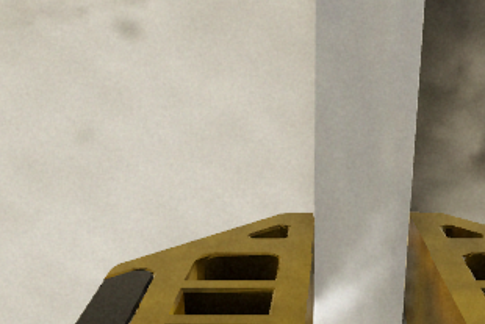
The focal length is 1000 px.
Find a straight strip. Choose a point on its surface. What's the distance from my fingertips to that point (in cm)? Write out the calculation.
Where the fingertips would meet: at (359, 242), depth ≈ 15.7 cm
Straight strip: at (363, 3), depth ≈ 13.0 cm
Ahead = object depth - fingertip depth = 13.0 - 15.7 = -2.7 cm
Right of the fingertips ≈ -0.1 cm
Down from the fingertips ≈ -3.5 cm
Distance = √(ahead² + right² + down²) = √((-2.7)² + (-0.1)² + (-3.5)²) = 4.4 cm
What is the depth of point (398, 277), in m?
0.154
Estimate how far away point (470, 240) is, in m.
0.137
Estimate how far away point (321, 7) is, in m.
0.130
